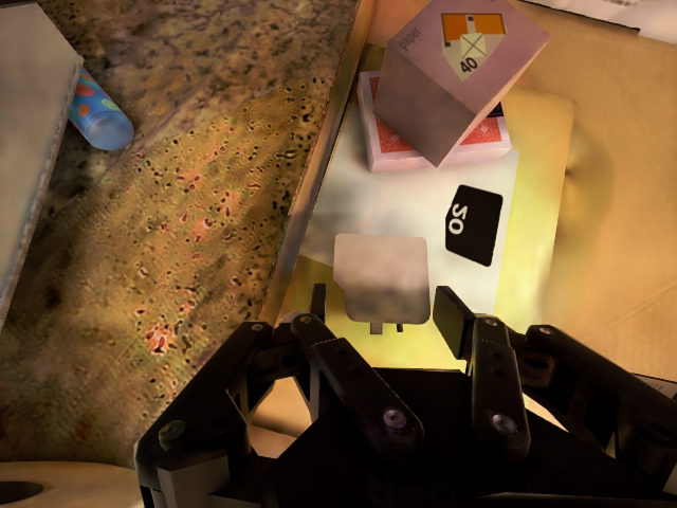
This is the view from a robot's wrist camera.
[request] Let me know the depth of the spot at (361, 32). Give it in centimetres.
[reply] 23.7 centimetres
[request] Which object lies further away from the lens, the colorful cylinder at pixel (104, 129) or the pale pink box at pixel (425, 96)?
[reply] The colorful cylinder
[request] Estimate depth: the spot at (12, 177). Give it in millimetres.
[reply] 158 millimetres
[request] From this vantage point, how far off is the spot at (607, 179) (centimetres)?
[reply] 23.7 centimetres
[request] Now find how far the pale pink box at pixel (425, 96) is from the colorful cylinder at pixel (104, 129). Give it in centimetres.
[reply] 21.9 centimetres
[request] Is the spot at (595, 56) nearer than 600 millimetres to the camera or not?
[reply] Yes
